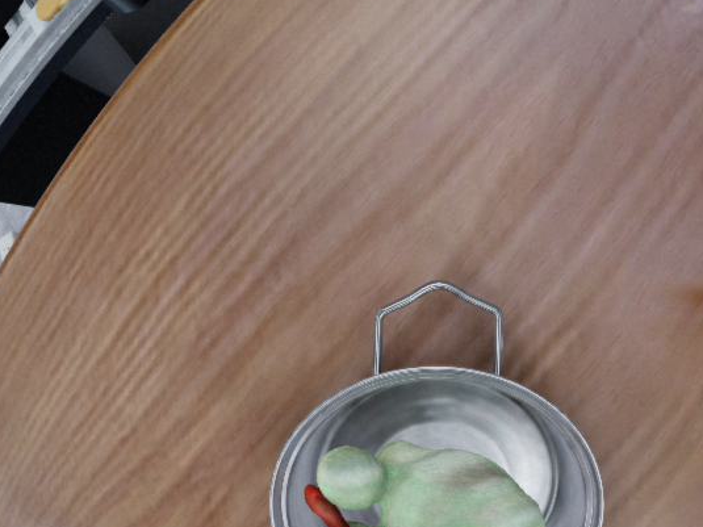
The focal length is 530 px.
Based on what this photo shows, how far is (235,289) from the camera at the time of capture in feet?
0.604

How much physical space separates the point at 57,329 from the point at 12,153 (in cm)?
37.5

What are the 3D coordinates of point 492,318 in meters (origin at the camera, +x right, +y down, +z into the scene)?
(0.046, 0.019, 0.170)

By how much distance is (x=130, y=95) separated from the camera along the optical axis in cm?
19.1

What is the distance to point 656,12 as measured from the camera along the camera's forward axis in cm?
15.7

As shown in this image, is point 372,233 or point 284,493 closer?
point 284,493

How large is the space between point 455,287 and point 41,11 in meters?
0.249

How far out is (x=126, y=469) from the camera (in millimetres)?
194

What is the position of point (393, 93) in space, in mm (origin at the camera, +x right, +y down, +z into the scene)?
(14, -58, 174)

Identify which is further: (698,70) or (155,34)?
(155,34)

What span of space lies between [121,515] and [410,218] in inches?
6.80

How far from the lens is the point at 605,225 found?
0.163 meters

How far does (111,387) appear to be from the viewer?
19.4 cm

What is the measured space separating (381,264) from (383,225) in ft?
0.043

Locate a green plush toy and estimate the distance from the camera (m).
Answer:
[415, 493], 0.118 m

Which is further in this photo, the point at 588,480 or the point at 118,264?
the point at 118,264

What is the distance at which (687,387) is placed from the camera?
0.159 metres

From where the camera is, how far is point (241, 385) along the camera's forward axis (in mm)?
185
